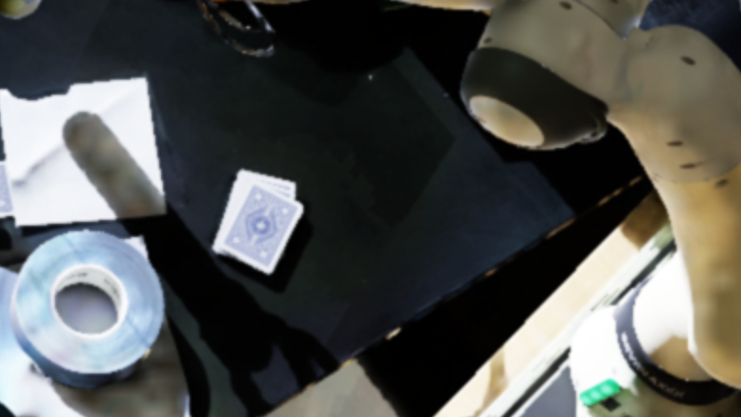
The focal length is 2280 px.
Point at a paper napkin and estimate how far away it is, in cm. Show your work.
Position in the image: (107, 143)
Opposite edges: (5, 159), (155, 145)
Size in pixels = √((155 - 5)² + (159 - 145)²) = 151 px
Actual size ≈ 16.6 cm
Distance from the camera = focal length × actual size / size in pixels = 2280 × 16.6 / 151 = 250.6 cm
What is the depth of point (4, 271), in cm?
238.1
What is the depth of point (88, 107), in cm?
248.8
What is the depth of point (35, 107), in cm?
248.2
